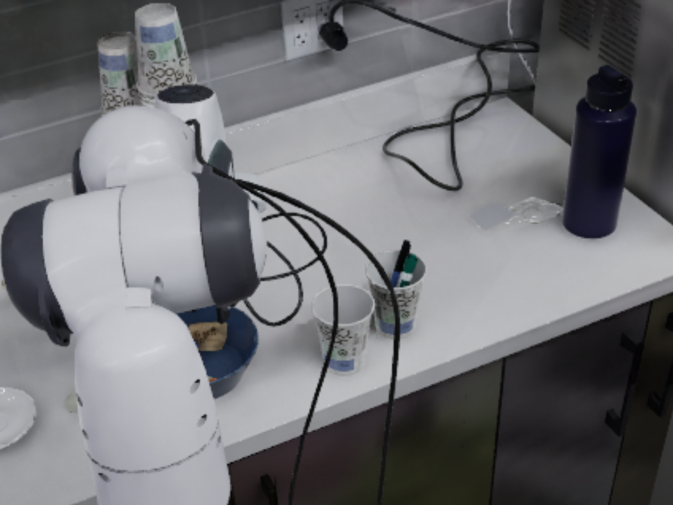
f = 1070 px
Would the dark blue water bottle at (588, 172) go between two walls 0.056 m apart? Return a boolean.
Answer: False
For this image, determine the depth of the dark blue water bottle at (588, 172). Measure in m. A rough figure will do.
Answer: 1.7 m.
